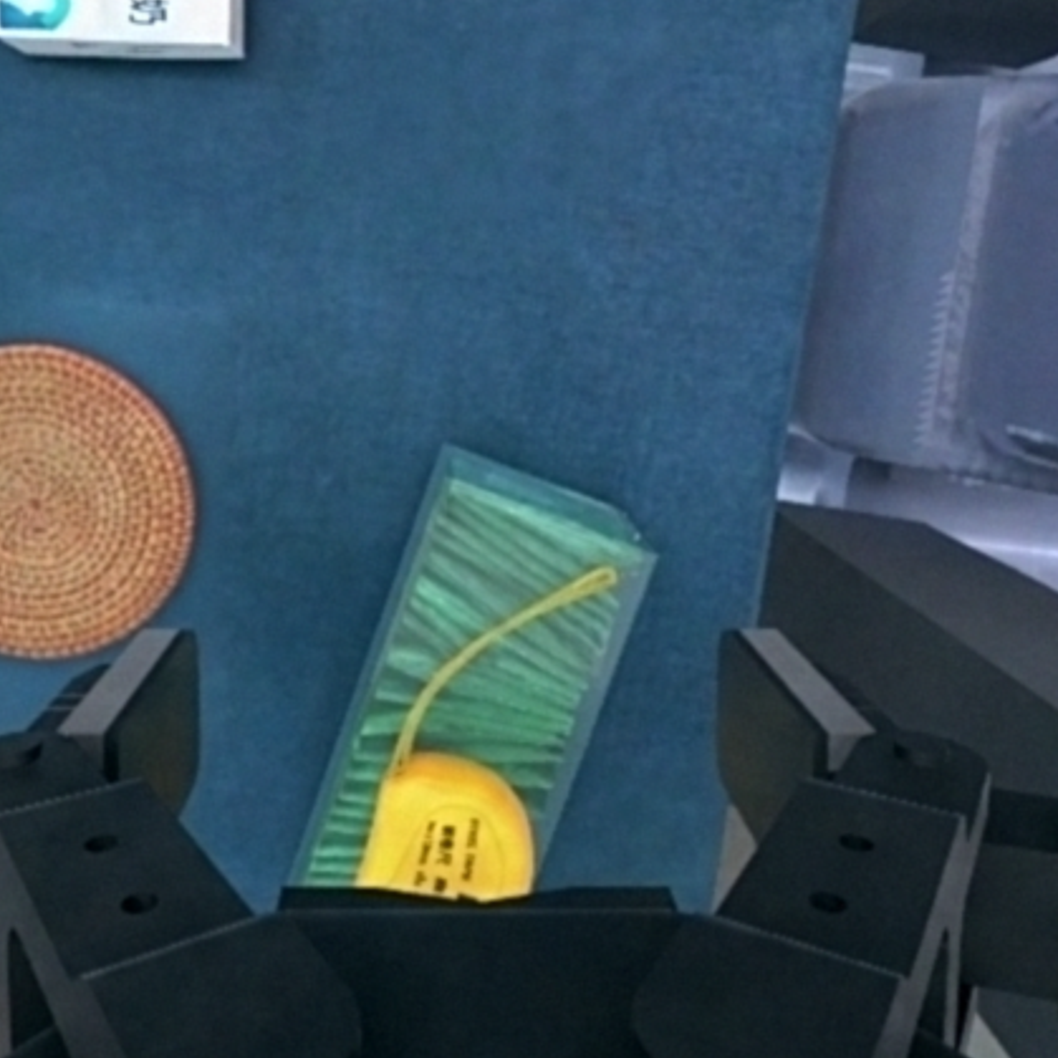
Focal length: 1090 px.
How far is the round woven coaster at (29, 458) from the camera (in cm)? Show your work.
Physical span ≈ 15.6 cm
Edge pixels: (34, 346), (34, 659)
Apparent span = 659 - 346 = 313 px
Distance from the camera = focal length × physical span / apparent span = 1090 × 15.6 / 313 = 54.3 cm
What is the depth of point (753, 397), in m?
0.532
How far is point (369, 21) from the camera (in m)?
0.515
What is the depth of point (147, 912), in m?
0.071
